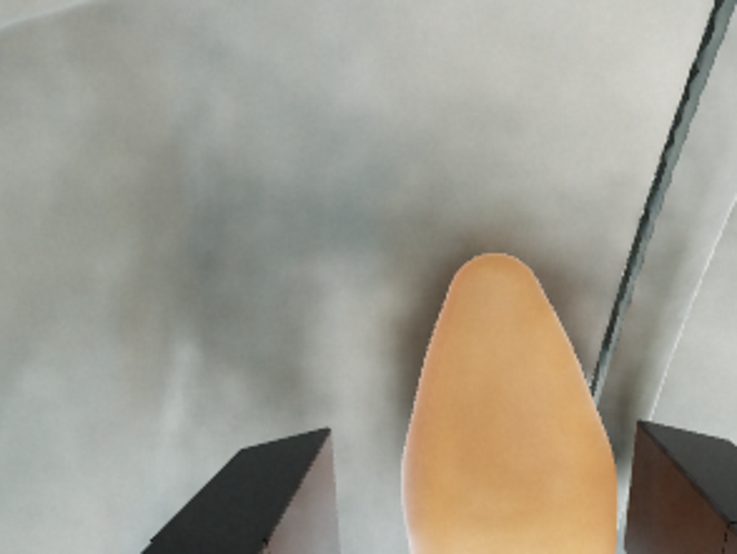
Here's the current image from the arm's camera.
- Say the depth of the spot at pixel (x=472, y=467).
[A] 2.9 inches
[B] 6.0 inches
- [A]
- From the camera's viewpoint, is the spot at pixel (x=432, y=470) closer in than the spot at pixel (x=294, y=214)?
[A] Yes
[B] No
- [A]
- Q: distance between the spot at pixel (x=640, y=126) and the orange carrot at (x=482, y=449)?
[A] 3.2 inches
[B] 1.9 inches
- [B]
- distance camera the spot at pixel (x=26, y=510)
[A] 6.5 inches
[B] 3.6 inches
- [B]
- Using depth, how far is the spot at pixel (x=294, y=214) from the spot at pixel (x=695, y=266)?
[A] 2.6 inches
[B] 5.5 inches
[C] 11.7 inches
[D] 25.1 inches
- [A]
